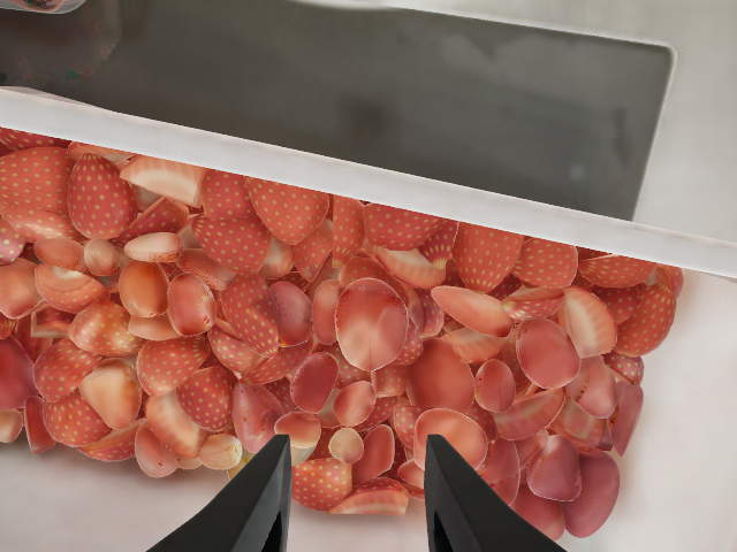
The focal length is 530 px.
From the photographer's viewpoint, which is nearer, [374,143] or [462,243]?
[462,243]

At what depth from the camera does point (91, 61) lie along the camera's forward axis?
0.764 ft

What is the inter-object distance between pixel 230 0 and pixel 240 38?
15 mm

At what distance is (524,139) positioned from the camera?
0.242 meters

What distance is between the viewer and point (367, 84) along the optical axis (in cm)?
23.6

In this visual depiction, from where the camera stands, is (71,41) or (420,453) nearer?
(420,453)

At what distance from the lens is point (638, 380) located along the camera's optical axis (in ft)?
0.718

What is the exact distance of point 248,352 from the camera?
20.5 centimetres

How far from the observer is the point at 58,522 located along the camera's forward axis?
0.193 m

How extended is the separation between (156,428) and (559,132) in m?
0.215

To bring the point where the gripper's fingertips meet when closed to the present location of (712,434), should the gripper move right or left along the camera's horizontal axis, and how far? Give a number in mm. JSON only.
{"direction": "right", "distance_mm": 121}

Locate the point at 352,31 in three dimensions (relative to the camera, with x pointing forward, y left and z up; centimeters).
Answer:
(23.0, 0.7, 10.6)

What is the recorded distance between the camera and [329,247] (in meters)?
0.196

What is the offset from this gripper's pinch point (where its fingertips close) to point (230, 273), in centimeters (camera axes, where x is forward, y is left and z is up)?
(8.9, 5.0, 3.9)

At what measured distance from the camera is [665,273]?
204 millimetres

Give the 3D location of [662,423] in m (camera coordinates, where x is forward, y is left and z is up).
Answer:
(0.213, -0.118, -0.059)

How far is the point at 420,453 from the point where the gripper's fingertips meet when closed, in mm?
92

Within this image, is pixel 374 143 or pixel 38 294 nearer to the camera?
pixel 38 294

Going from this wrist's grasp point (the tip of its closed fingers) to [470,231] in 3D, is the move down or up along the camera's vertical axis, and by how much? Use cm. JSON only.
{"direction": "up", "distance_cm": 5.5}

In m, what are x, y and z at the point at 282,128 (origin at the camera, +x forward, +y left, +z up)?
(0.241, 0.039, 0.067)

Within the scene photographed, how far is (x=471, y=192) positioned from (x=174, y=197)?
0.357ft

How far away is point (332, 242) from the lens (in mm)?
197

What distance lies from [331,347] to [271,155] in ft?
0.327

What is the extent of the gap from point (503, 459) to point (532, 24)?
0.187 meters

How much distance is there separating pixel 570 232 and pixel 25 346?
0.207 meters
